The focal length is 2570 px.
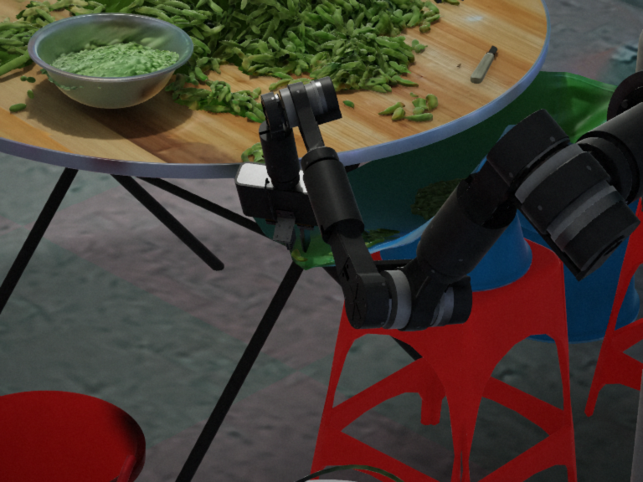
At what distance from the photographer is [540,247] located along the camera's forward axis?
4.145 metres

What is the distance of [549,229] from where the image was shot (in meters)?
3.080

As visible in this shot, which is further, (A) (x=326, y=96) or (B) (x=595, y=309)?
(B) (x=595, y=309)

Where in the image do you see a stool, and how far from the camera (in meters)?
(491, 320), 3.998 meters

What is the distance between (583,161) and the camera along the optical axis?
10.042ft

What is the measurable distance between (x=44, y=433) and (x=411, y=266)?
32.12 inches

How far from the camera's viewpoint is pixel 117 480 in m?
3.710

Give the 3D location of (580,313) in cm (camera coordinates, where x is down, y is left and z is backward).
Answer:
(13.5, -48.2, -477.4)

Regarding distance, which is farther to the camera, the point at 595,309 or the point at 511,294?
the point at 595,309

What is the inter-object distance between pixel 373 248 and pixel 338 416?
0.573 meters

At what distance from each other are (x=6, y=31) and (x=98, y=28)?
16.0 cm

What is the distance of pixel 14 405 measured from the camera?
3908 mm

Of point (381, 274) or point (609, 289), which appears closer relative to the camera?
point (381, 274)

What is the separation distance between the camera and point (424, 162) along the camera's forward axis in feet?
13.678

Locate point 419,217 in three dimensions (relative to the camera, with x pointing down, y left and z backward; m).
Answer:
(-0.037, -0.153, -4.033)

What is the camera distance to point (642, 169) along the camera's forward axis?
123.02 inches

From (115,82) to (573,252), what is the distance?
3.339 ft

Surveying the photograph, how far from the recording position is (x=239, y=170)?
371.6 cm
